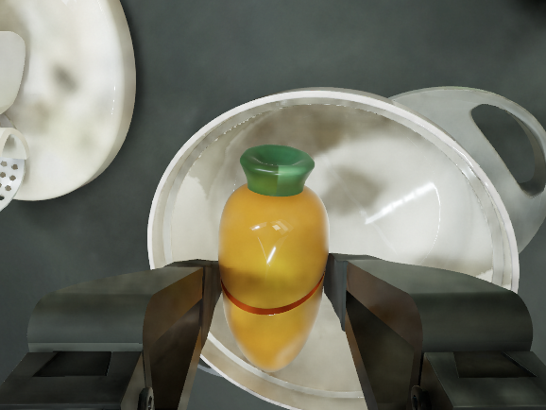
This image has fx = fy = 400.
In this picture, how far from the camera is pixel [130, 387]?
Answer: 63 mm
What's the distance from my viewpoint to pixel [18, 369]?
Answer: 64 mm
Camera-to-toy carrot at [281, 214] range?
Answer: 114 mm
